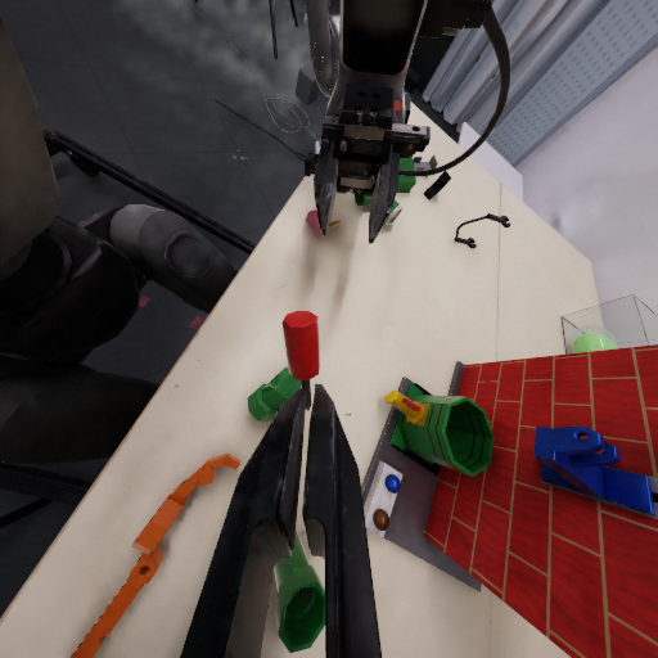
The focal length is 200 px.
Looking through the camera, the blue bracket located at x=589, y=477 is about 5.3 in away.
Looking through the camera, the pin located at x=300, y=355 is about 3.1 in away.
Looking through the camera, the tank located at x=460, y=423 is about 8.8 in away.
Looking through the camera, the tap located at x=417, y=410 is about 7.9 in away.
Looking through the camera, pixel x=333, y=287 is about 10.1 in away.
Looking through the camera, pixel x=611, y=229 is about 24.9 in away.
